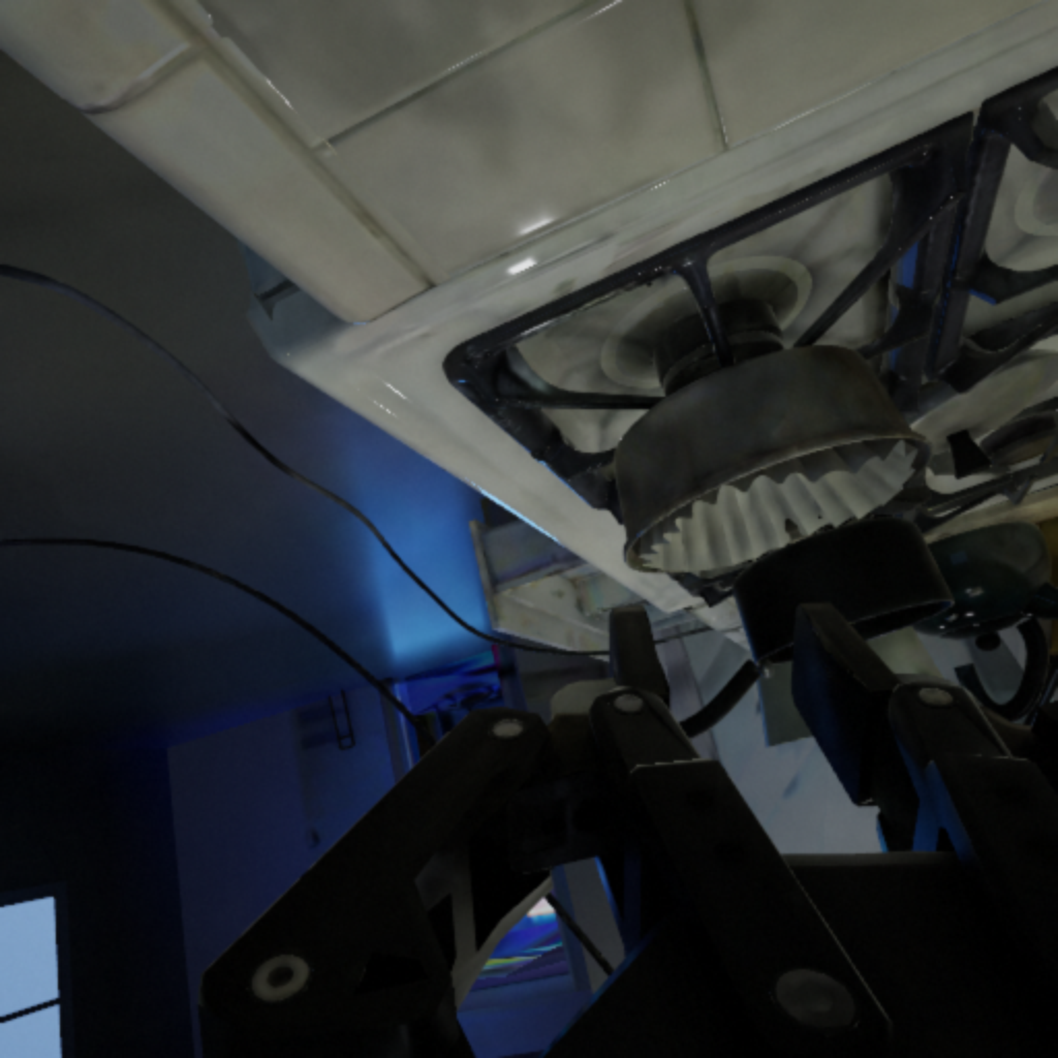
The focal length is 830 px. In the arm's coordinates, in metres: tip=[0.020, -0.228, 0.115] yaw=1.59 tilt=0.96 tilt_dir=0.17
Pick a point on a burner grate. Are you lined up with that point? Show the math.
Burner grate: pixel (932, 151)
Where the gripper would land if lowered vertically: (530, 36)
Offset right in the picture ≈ 0.154 m
Offset up in the picture ≈ -0.087 m
Picture right, in the arm's axes = (cos(yaw), sin(yaw)) = (cos(1.59), sin(1.59)) = (-0.019, 1.000)
Picture up, in the arm's axes = (-sin(yaw), cos(yaw)) = (-1.000, -0.019)
Move = offset right · picture right + offset up · picture up = 0.154 · (-0.019, 1.000) + (-0.087) · (-1.000, -0.019) = (0.084, 0.156) m
Target = tip + move = (0.020, -0.228) + (0.084, 0.156) = (0.104, -0.072) m
Distance to move = √(0.084² + 0.156²) = 0.177 m
Lined up (within 0.02 m)? 0.177 ≥ 0.02, so no
